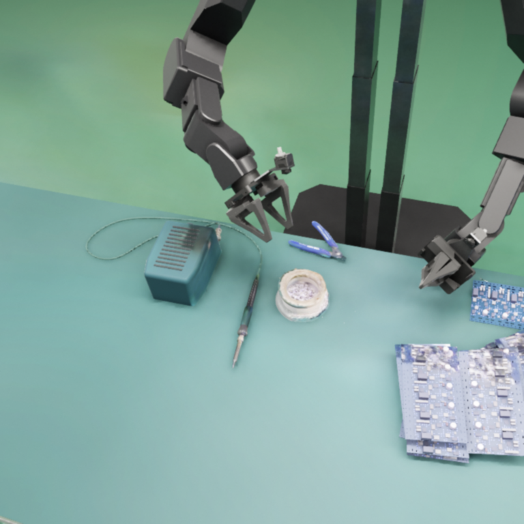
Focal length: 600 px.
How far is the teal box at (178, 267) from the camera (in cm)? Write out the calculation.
Physical size ≈ 17.9 cm
Edges: (165, 301), (196, 225)
Apparent size = √((196 − 165)² + (301 − 225)²) = 82 px
Distance from the camera = focal length × physical size / apparent size = 600 × 17.9 / 82 = 131.0 cm
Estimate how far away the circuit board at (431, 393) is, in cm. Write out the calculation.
Physical size ≈ 10.3 cm
Edges: (403, 395), (461, 392)
Apparent size = √((461 − 403)² + (395 − 392)²) = 58 px
Distance from the camera = focal length × physical size / apparent size = 600 × 10.3 / 58 = 106.6 cm
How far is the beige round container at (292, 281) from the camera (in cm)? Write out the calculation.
Physical size ≈ 9.8 cm
Edges: (278, 290), (325, 290)
Apparent size = 325 − 278 = 47 px
Distance from the camera = focal length × physical size / apparent size = 600 × 9.8 / 47 = 125.1 cm
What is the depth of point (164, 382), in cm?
117.3
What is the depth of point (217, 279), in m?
1.323
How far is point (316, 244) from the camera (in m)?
1.362
